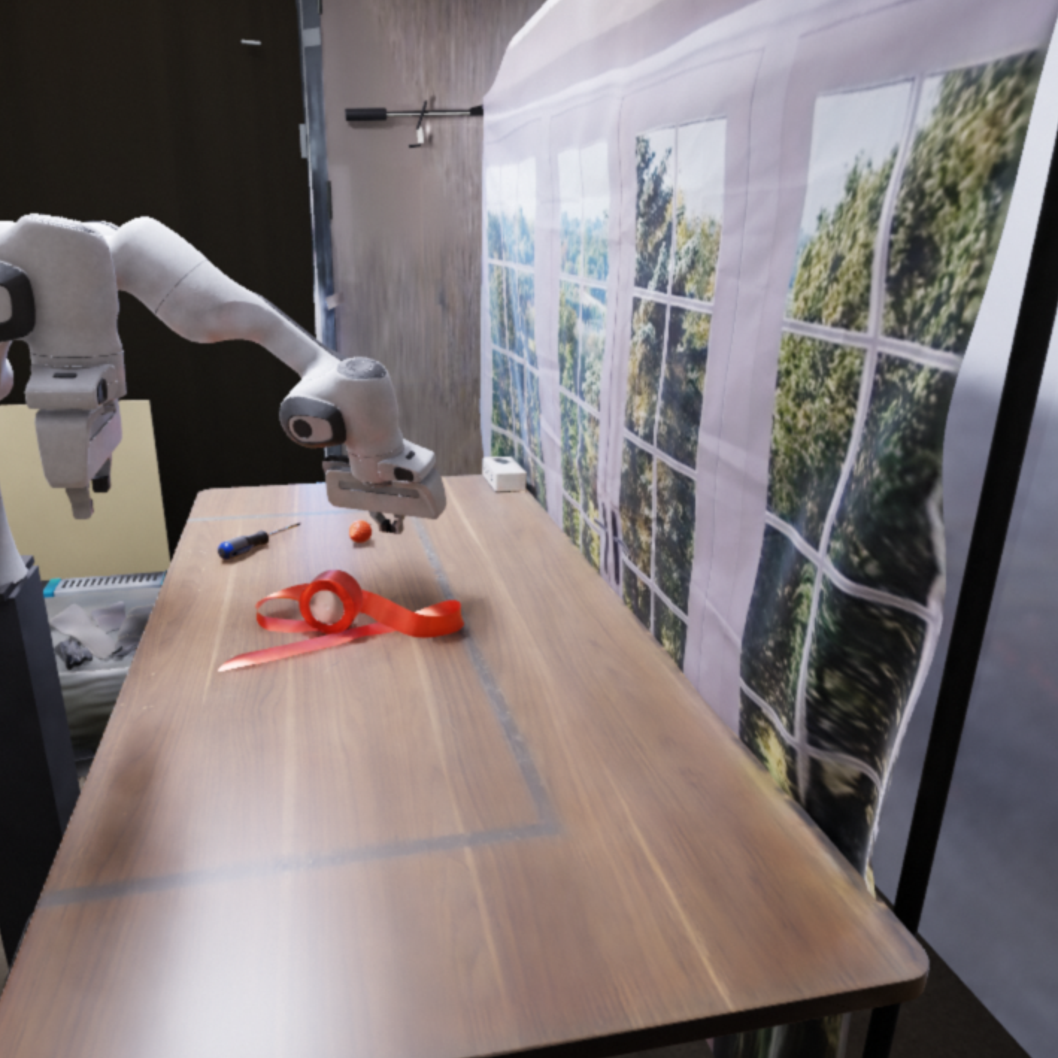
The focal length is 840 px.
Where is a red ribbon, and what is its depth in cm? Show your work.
Position in the image: (339, 596)
Endpoints: (328, 570), (340, 642)
Apparent size = √((340 − 328)² + (642 − 570)²) = 73 px
Physical size ≈ 10.8 cm
Distance from the camera = focal length × physical size ÷ apparent size = 840 × 10.8 ÷ 73 = 124.3 cm
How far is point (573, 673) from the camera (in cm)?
113.4
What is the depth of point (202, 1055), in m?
0.614
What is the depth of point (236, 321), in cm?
122.9
